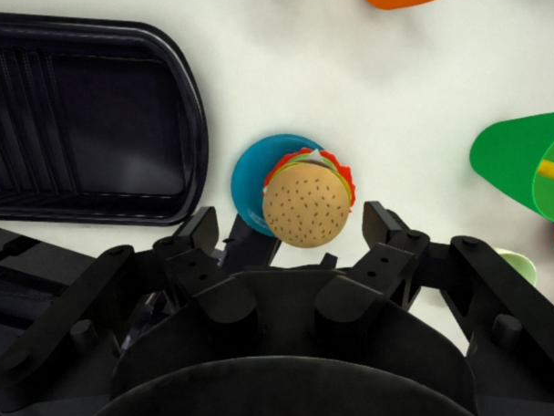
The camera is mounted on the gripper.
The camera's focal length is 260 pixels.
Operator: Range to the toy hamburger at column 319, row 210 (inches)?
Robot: 7.2in.
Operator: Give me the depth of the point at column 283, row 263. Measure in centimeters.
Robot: 28.4cm.
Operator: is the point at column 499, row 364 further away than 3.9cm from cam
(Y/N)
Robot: Y.
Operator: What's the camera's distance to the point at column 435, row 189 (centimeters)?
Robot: 25.5cm.
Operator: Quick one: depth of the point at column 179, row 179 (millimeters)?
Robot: 245mm.
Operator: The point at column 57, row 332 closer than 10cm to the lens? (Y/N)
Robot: Y.
